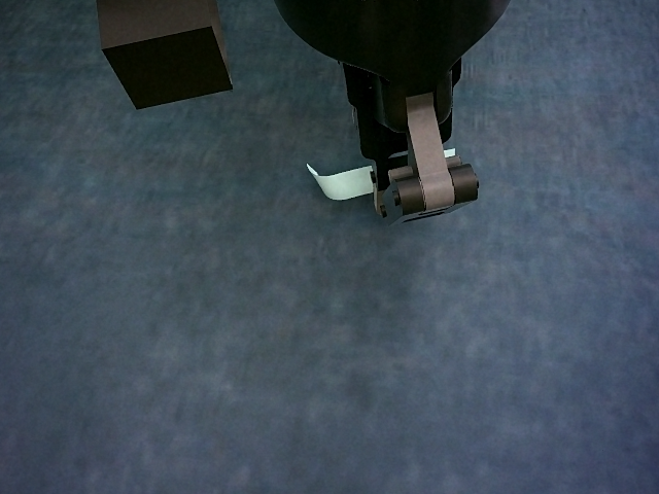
The direct distance between point (150,20) and the narrow pale paper strip at (347,185) works out to 0.20 metres.
In camera coordinates, point (414,148) has a depth of 0.22 metres.
Seen from the camera, of the narrow pale paper strip at (347,185) and point (342,12) the further one is the narrow pale paper strip at (347,185).
Point (391,77) has a depth from the camera of 0.21 metres.
From the viewpoint, point (368,96) is farther than point (390,77) by approximately 0.03 metres.
The range from the camera to point (416,183) is 0.22 metres.
